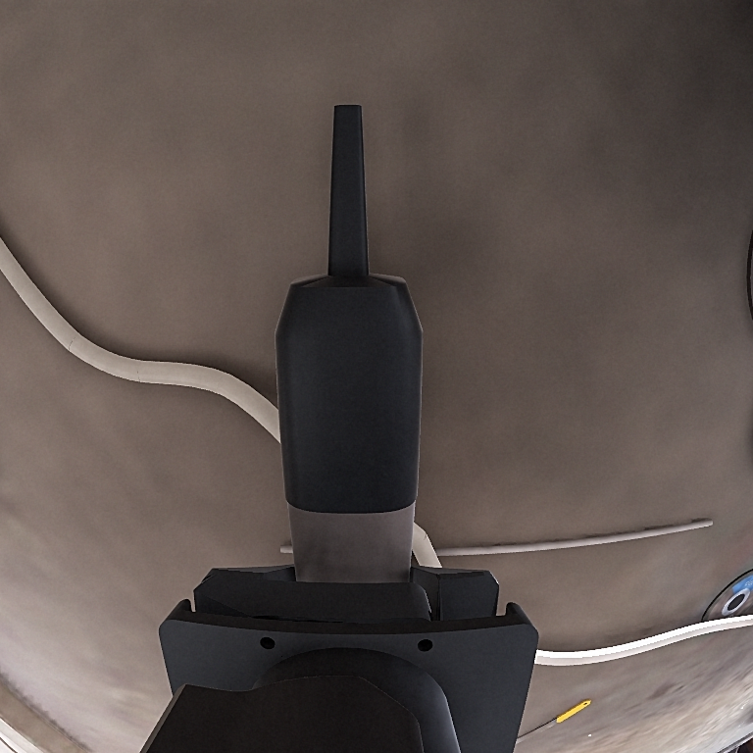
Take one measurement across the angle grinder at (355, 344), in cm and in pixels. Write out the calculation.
True span ≈ 4.4 cm
Edges: (274, 344), (422, 344)
Apparent span = 422 - 274 = 148 px
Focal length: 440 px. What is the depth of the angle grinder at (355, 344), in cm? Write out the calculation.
Depth = focal length * true span / apparent span = 440 * 4.4 / 148 = 13.1 cm
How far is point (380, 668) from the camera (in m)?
0.089
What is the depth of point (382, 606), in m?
0.110
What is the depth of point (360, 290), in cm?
12.3
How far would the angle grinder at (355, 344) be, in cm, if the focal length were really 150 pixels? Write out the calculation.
Depth = focal length * true span / apparent span = 150 * 4.4 / 148 = 4.5 cm
